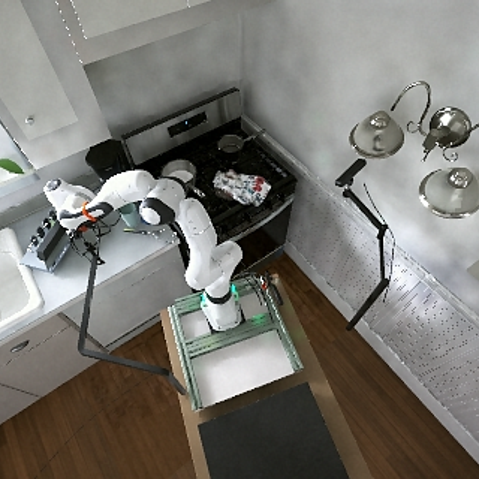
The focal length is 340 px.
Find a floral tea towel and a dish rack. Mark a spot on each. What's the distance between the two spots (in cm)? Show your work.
Floral tea towel: at (240, 187), depth ≈ 182.9 cm
Dish rack: at (45, 255), depth ≈ 155.2 cm
Offset in the image plane ≈ 96.5 cm
Depth offset = 182.9 − 155.2 = 27.7 cm
Straight-line distance = √(offset in the image plane² + depth offset²) = √(96.5² + 27.7²) = 100.4 cm
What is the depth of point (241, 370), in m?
1.495
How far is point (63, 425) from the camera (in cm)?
206.5
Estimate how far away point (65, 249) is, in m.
1.668
